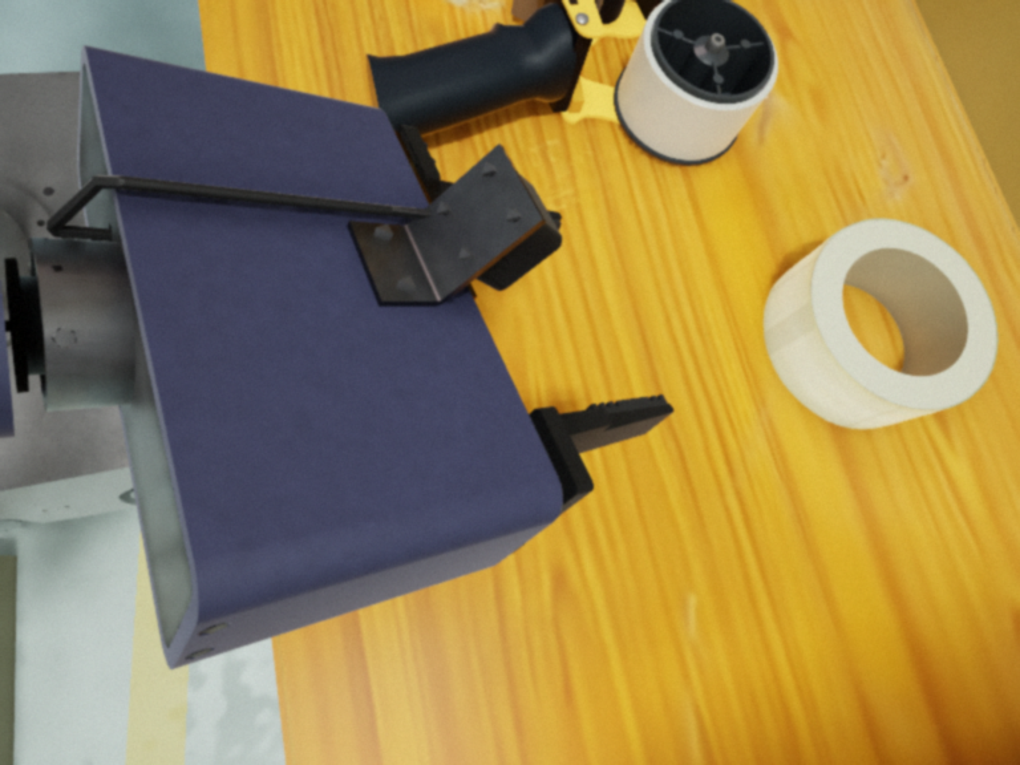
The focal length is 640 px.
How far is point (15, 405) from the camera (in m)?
0.720
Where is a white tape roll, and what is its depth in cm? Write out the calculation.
Location: (960, 347)
Edges: (779, 377), (978, 277)
Size in pixels = √((978 - 779)² + (377 - 277)²) = 223 px
Actual size ≈ 12.4 cm
Distance = focal length × actual size / size in pixels = 640 × 12.4 / 223 = 35.6 cm
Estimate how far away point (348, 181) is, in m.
0.178
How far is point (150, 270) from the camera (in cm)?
13.1
